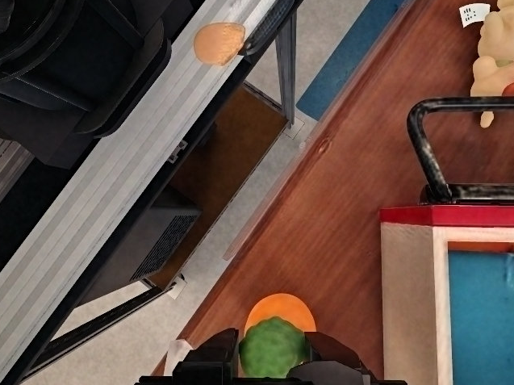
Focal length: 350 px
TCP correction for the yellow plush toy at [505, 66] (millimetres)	141 to the right and 151 up
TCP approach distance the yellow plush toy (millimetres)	28
